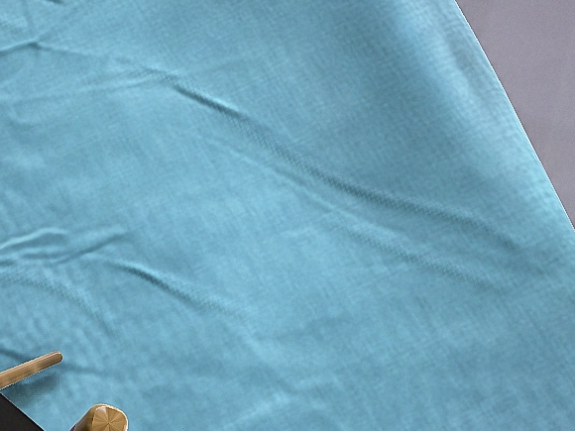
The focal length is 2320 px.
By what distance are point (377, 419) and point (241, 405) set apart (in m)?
0.043

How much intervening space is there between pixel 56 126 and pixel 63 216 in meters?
0.036

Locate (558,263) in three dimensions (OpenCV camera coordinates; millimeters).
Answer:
(89, 16, 759)

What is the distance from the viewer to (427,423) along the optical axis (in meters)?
0.730

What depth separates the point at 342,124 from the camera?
2.580 ft

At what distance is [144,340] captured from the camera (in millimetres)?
745

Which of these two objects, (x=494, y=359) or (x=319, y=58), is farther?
(x=319, y=58)

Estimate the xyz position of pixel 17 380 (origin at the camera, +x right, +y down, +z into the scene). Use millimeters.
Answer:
(-86, 52, 733)

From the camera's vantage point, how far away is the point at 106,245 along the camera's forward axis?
0.762 meters

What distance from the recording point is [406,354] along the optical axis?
2.436 ft

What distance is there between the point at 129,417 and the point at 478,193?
0.140 metres

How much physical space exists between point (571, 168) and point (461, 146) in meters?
0.876

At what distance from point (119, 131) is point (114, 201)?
1.10 inches

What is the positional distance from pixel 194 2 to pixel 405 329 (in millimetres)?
147

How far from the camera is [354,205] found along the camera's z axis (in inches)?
30.33

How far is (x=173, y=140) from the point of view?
2.570ft

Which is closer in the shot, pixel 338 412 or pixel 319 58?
pixel 338 412

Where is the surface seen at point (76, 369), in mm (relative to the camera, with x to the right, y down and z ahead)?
(-67, 49, 740)

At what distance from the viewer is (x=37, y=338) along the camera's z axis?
2.446 feet

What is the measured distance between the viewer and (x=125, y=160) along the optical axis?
779 mm
